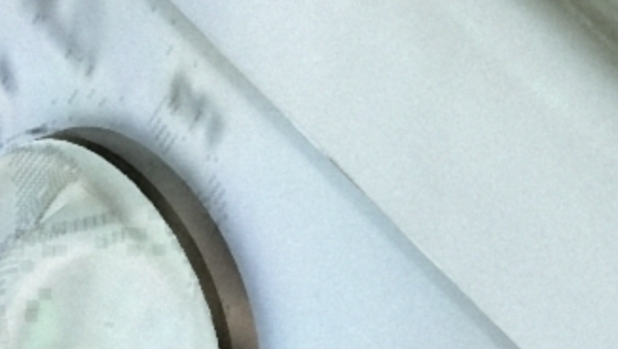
What's the distance to the burner knob at pixel (114, 327) from the camera position? Roughly is fine.
The burner knob at pixel (114, 327) sits about 0.33 metres away.
Need depth of pixel (65, 203) from the camera. Roughly is fine.
Estimated at 0.33 metres.
How far is pixel (472, 262) from me, looking through this camera? Roughly is fine.
I'd estimate 0.30 metres.
What distance separates pixel (508, 327) from pixel (165, 213)? Roughly is fine.
They're about 0.05 metres apart.
What's the length of the vector from the burner knob at pixel (114, 327) to pixel (378, 164)? Roughly is fine.
0.04 metres
Give me the depth of pixel (165, 213). Roughly is fine.
It's 0.34 metres away.
Straight-line distance, pixel (429, 215) to pixel (65, 203)? Roughly is fine.
Approximately 0.05 metres.
